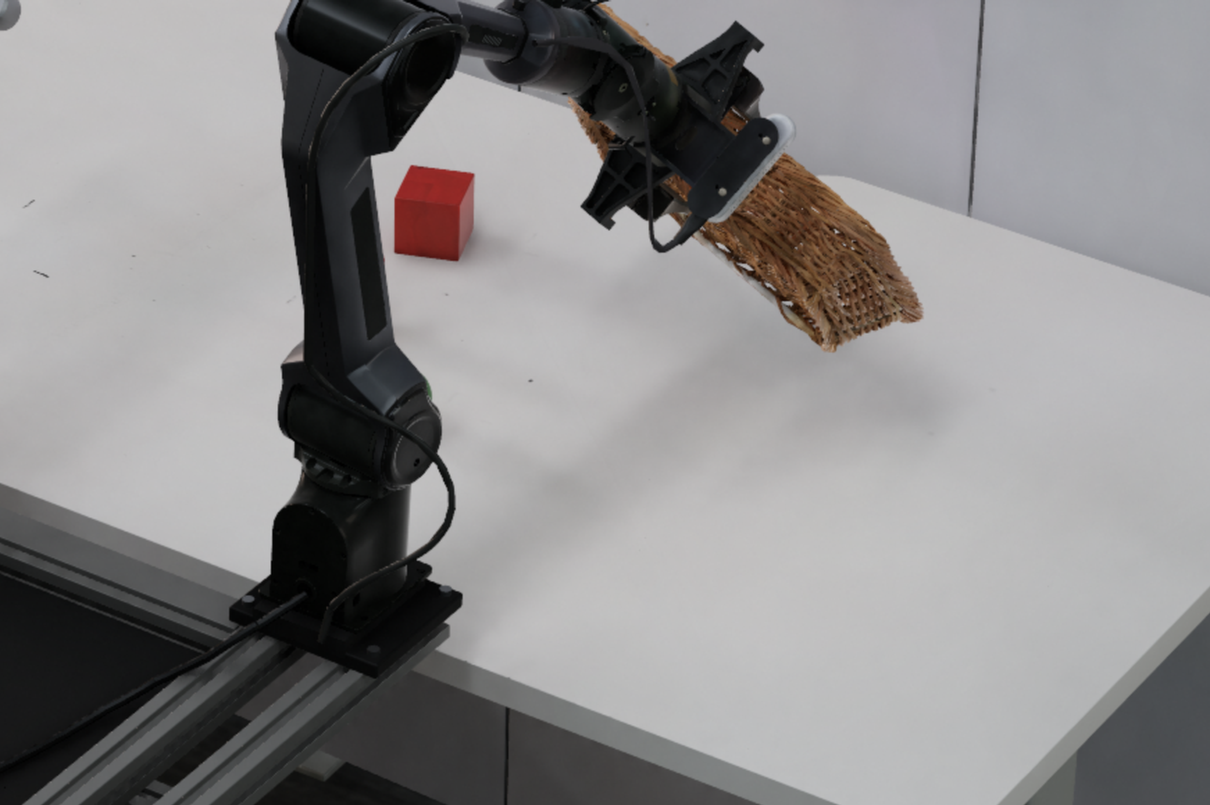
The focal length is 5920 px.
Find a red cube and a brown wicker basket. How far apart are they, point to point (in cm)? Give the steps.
Red cube: pixel (446, 200), depth ~ 436.8 cm
Brown wicker basket: pixel (774, 215), depth ~ 405.6 cm
Gap in the image plane ~ 23.5 cm
Depth gap = 436.8 - 405.6 = 31.2 cm
Total distance = sqrt(gap in the image plane**2 + depth gap**2) = sqrt(23.5**2 + 31.2**2) = 39.1 cm
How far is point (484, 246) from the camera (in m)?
4.409
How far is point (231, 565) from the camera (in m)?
4.051
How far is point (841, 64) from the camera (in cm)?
446.1
